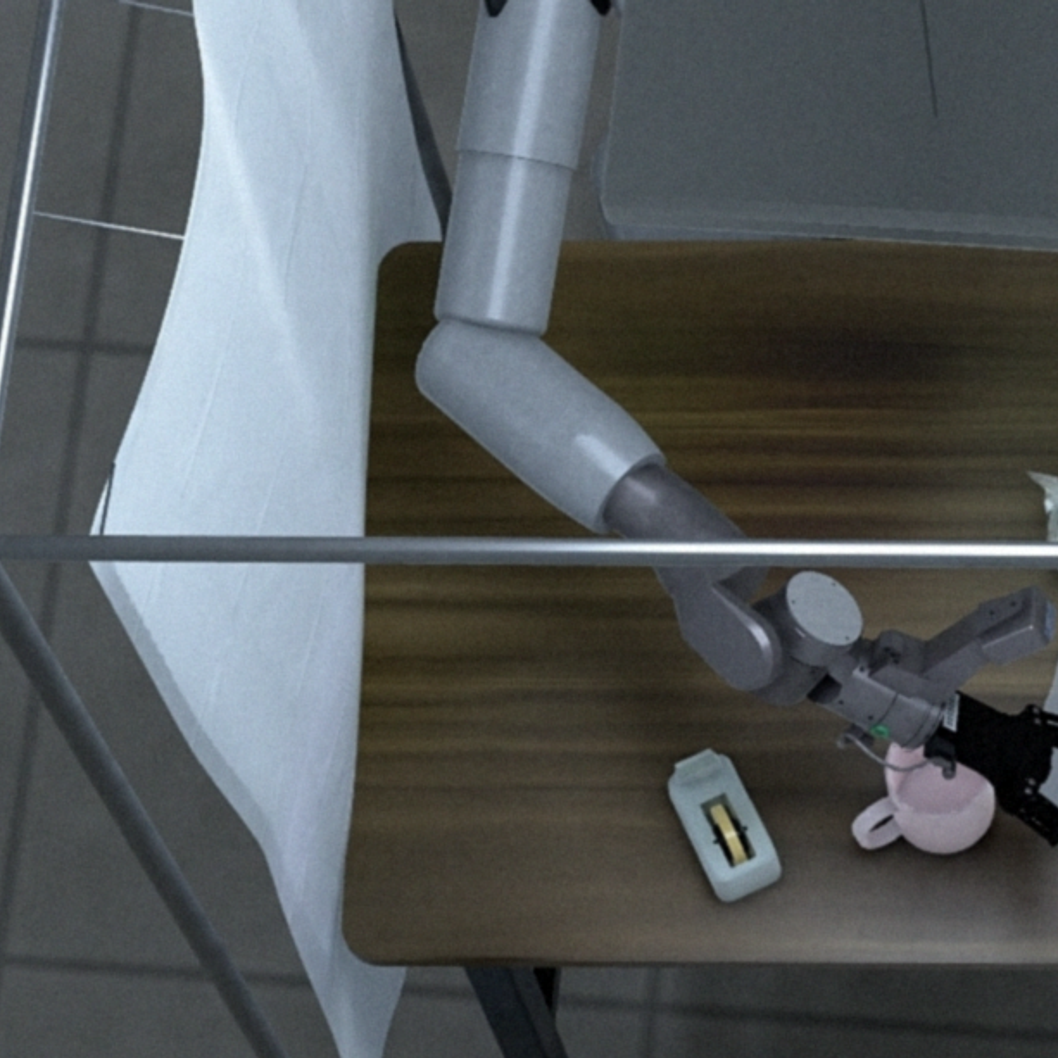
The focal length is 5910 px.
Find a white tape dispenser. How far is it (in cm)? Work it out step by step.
Location: (727, 844)
Endpoints: (691, 757), (754, 890)
Span in the image = √((754 − 691)² + (890 − 757)²) = 147 px
Physical span ≈ 11.3 cm
Distance = focal length × physical span / span in the image = 5910 × 11.3 / 147 = 454.3 cm
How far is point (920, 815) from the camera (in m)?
4.479
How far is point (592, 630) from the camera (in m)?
4.647
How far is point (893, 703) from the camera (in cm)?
425.8
